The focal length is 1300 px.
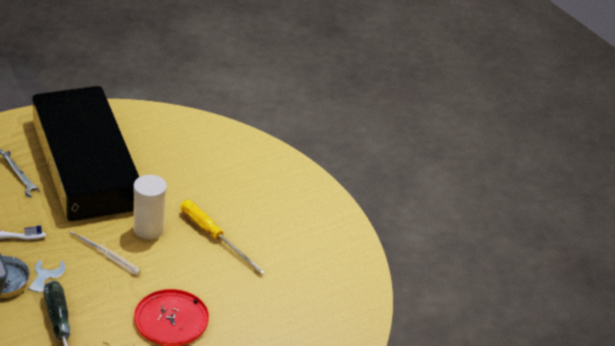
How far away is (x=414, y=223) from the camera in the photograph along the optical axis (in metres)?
3.495

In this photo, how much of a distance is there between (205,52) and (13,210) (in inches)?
70.77

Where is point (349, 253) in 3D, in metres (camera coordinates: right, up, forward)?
(0.073, -0.140, 2.278)

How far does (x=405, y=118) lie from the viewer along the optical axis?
3851 mm

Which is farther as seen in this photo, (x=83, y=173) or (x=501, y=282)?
(x=501, y=282)

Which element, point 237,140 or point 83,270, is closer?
point 83,270

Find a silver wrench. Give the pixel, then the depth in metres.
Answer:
(5, 154), 2.369 metres

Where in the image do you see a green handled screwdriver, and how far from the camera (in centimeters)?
(61,326), 204.4 centimeters

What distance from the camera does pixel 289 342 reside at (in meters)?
2.102

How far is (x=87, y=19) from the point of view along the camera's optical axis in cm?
408.4

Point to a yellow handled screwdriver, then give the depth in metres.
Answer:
(205, 223), 2.267 metres

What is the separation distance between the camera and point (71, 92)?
2.449 metres

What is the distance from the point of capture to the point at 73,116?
239.4 cm

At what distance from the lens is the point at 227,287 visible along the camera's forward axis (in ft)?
7.163

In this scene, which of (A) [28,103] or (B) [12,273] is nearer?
(B) [12,273]

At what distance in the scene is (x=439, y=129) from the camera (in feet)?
12.559

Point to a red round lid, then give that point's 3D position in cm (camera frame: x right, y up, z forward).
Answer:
[194,329], at (-18.2, -25.2, 210.1)

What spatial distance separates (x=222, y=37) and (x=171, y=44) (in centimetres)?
16.6

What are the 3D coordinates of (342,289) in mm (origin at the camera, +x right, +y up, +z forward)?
(59, -198, 2207)

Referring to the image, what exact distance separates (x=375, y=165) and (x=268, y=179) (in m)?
1.284

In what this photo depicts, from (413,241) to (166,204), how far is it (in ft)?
4.057

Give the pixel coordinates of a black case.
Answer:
(68, 138)
